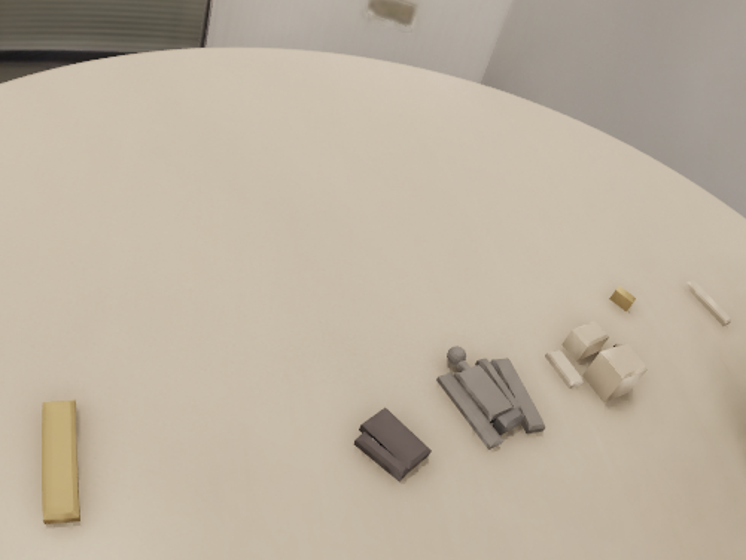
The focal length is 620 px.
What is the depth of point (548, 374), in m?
0.248
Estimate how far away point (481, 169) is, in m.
0.352
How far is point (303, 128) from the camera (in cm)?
32.6
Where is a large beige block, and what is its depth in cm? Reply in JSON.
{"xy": [612, 364], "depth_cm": 23.9}
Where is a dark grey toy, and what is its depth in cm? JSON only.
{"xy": [483, 395], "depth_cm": 22.2}
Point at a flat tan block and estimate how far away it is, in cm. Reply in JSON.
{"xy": [52, 463], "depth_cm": 15.7}
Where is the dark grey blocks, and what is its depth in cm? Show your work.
Pixel: (395, 459)
Edge pixels: (365, 421), (414, 467)
Size in pixels = √((414 - 365)² + (467 - 421)²) = 67 px
Real size ≈ 2.2 cm
Depth = focal length · real size / size in pixels = 620 · 2.2 / 67 = 20.4 cm
